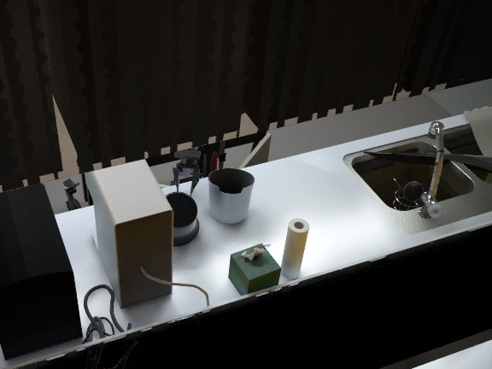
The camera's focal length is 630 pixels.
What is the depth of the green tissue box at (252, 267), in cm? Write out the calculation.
Physical size ~ 13.7 cm
Opposite edges: (246, 248), (260, 290)
Size in pixels = sqrt((260 - 246)**2 + (290 - 248)**2) = 44 px
Depth = focal length * physical size / size in pixels = 630 * 13.7 / 44 = 196.2 cm
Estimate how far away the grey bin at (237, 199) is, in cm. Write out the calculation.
Physical size ~ 20.1 cm
Opposite edges: (231, 168), (231, 223)
Size in pixels = 223 - 168 = 55 px
Depth = focal length * physical size / size in pixels = 630 * 20.1 / 55 = 230.2 cm
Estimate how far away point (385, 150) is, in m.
2.590
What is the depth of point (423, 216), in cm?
229.1
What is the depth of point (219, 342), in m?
2.072
